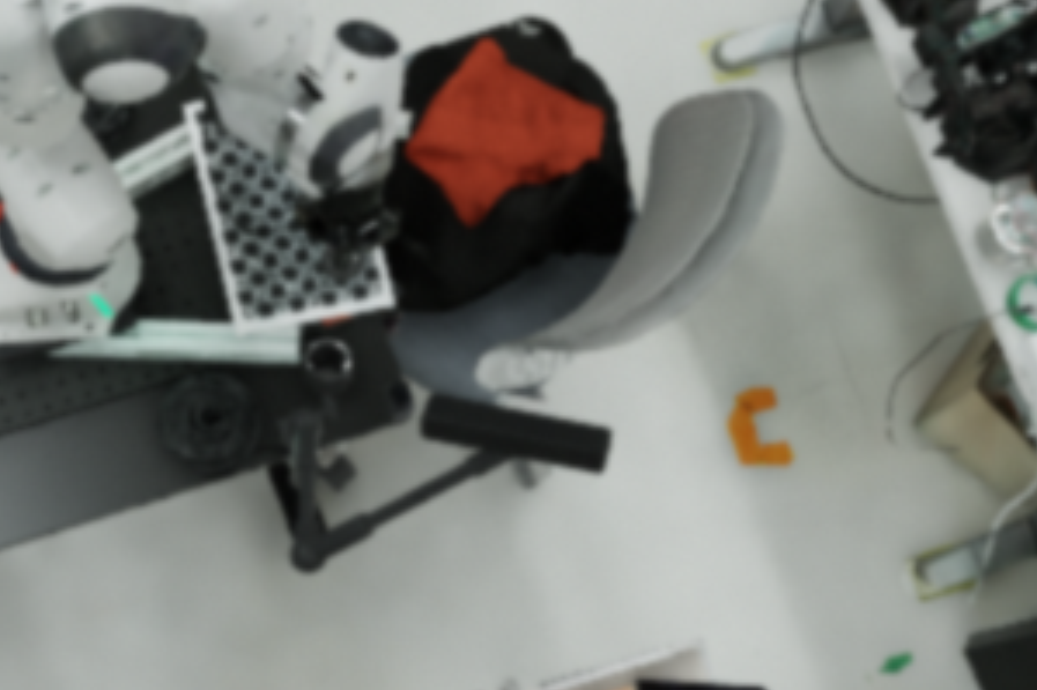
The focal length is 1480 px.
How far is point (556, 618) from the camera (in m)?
2.700
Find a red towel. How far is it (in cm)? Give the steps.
Pixel: (483, 143)
Edges: (437, 91), (548, 179)
Span in the image = sqrt((548 - 437)^2 + (179 - 91)^2) = 142 px
Real span ≈ 19.1 cm
Distance = focal length * real span / span in the image = 1480 * 19.1 / 142 = 199.1 cm
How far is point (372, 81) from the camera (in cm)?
156.3
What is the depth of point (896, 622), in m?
2.797
